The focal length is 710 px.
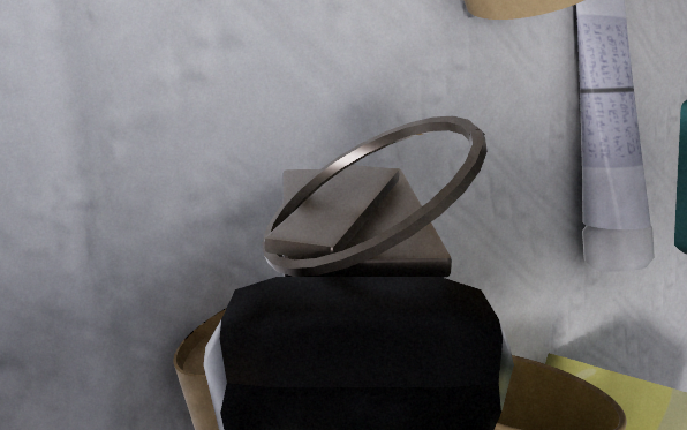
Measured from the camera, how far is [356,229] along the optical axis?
0.08 m

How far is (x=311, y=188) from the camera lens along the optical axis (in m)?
0.09

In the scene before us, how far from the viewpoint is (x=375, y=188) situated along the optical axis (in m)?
0.09

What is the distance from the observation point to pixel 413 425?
63mm

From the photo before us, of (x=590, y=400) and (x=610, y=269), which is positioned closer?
(x=590, y=400)

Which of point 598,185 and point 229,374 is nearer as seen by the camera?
point 229,374

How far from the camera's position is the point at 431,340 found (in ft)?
0.21

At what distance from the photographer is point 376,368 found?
0.06 m

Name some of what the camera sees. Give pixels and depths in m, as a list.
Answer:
- black car key (315, 398): 0.062 m
- white cream tube (608, 150): 0.306 m

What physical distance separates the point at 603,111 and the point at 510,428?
154mm

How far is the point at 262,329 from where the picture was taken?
0.206ft

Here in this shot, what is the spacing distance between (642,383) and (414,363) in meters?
0.26

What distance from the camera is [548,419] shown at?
27.3cm

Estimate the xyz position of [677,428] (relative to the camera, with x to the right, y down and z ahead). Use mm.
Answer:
(127, 81, 274)

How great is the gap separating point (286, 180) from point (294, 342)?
0.04 metres

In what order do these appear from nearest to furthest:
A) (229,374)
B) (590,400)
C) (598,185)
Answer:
(229,374) → (590,400) → (598,185)

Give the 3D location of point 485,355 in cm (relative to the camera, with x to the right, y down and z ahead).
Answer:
(1.3, 1.3, 6.4)
